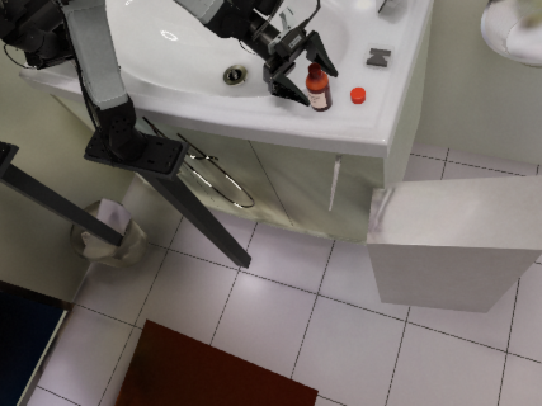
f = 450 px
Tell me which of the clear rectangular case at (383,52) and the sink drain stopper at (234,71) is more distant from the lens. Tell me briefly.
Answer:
The sink drain stopper.
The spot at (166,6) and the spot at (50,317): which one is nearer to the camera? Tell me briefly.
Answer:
Going with the spot at (166,6).
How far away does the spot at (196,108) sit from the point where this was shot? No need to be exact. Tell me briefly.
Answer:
Approximately 92 centimeters.
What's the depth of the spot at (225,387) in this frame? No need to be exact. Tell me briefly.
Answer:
Around 144 centimeters.
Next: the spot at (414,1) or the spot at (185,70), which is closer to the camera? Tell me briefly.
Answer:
Looks like the spot at (414,1).
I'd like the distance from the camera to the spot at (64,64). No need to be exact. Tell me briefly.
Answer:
Estimated at 107 centimeters.
